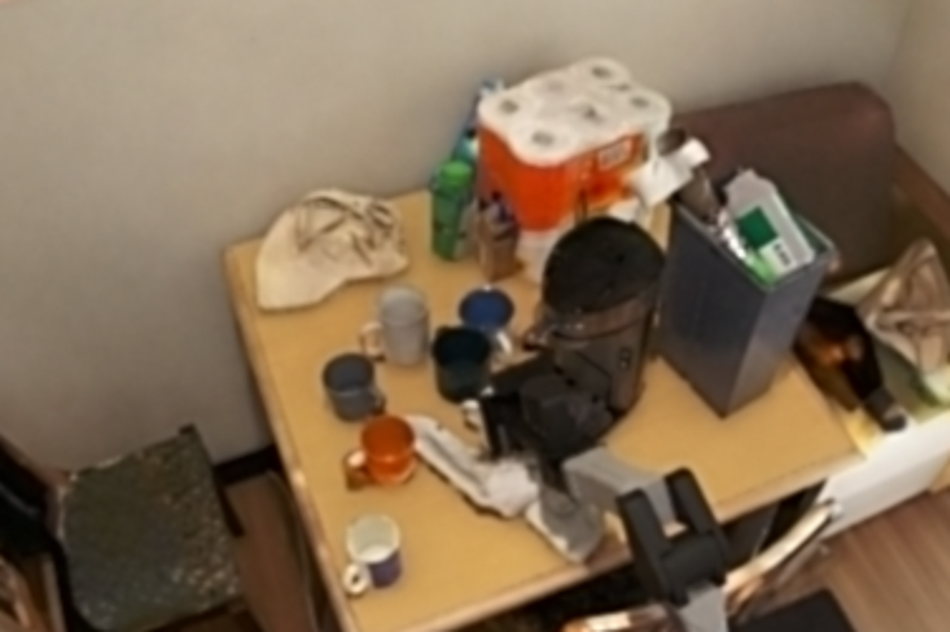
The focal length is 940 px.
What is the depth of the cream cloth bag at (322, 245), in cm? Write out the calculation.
Real size ~ 27.9 cm
Edges: (257, 256), (403, 233)
Apparent size = sqrt((403 - 257)**2 + (256 - 233)**2) = 148 px
Distance from the camera = focal length * real size / apparent size = 940 * 27.9 / 148 = 177.2 cm
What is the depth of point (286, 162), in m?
1.658
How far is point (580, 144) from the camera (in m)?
1.533
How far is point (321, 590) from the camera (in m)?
2.175
